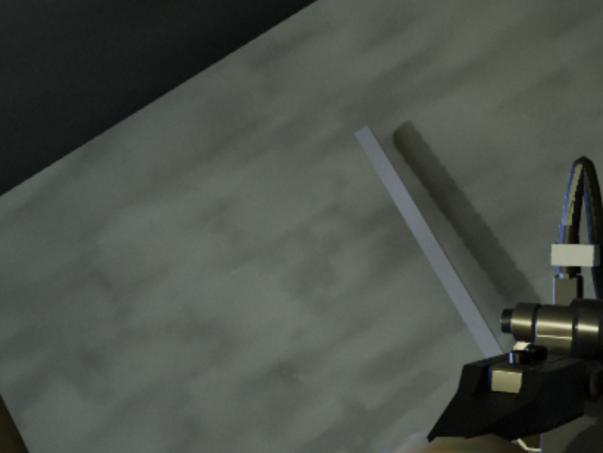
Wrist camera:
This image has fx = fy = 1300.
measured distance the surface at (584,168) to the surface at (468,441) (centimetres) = 25
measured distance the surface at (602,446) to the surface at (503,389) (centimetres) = 6
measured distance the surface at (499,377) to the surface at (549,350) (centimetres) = 3
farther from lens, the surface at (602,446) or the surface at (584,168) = surface at (584,168)
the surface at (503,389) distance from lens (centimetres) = 29
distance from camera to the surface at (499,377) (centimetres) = 29
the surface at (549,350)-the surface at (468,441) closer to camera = surface at (468,441)
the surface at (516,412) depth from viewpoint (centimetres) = 27
